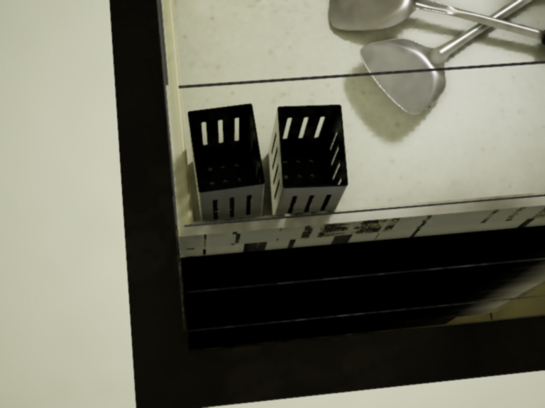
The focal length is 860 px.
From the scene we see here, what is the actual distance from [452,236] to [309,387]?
724mm

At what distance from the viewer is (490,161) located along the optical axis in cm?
94.7

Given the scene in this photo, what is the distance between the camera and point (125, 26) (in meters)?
1.819

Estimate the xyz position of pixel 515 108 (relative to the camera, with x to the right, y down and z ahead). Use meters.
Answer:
(0.273, -0.107, 0.969)

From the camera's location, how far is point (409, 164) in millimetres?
937

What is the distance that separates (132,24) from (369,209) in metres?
1.139

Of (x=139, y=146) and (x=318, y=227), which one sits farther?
(x=139, y=146)

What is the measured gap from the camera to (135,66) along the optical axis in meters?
1.793

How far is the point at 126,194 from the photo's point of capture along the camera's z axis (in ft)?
5.601

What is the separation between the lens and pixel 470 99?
0.968 metres

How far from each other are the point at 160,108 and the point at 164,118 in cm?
2.5

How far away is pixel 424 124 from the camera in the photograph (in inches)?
37.54

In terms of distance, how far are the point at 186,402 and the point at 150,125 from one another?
559 millimetres

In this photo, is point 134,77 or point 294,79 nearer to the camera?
point 294,79

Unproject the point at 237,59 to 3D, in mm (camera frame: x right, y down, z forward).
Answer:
(-39, -161, 958)

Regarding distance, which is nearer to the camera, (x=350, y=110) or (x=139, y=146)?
(x=350, y=110)

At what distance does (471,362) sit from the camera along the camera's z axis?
166.5 centimetres
